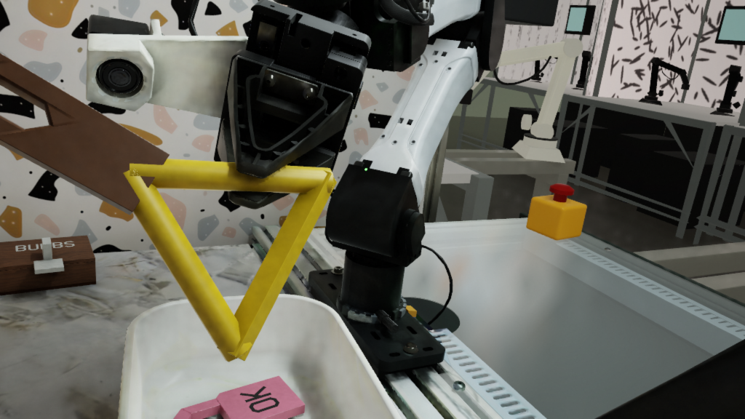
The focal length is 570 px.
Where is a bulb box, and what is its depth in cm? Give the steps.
Pixel: (28, 268)
Edges: (43, 237), (49, 290)
Apparent span = sqrt((49 - 43)**2 + (290 - 237)**2) = 53 px
Actual span ~ 5.5 cm
Depth = focal length * actual span / apparent span = 570 * 5.5 / 53 = 59.2 cm
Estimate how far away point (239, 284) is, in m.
0.665
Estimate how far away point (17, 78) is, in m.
0.214
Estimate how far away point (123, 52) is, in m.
0.281
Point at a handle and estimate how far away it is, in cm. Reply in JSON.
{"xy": [70, 140], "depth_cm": 22.0}
